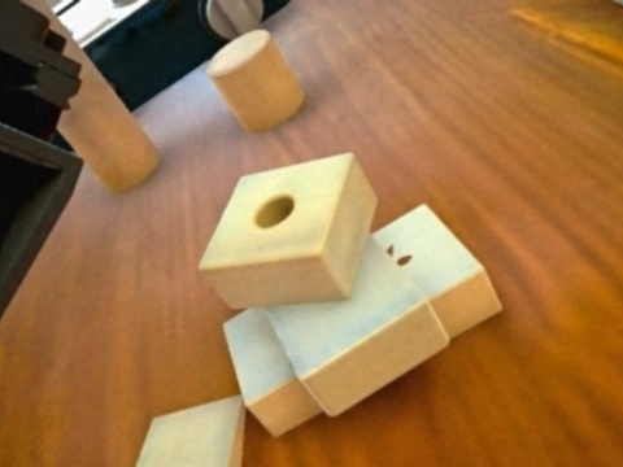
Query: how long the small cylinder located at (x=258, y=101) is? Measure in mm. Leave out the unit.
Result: 41
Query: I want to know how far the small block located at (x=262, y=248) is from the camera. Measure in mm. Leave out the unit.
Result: 132
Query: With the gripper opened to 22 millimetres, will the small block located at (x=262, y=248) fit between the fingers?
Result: no
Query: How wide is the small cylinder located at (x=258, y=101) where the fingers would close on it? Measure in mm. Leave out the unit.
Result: 28
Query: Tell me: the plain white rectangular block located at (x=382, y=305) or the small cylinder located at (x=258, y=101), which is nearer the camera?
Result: plain white rectangular block
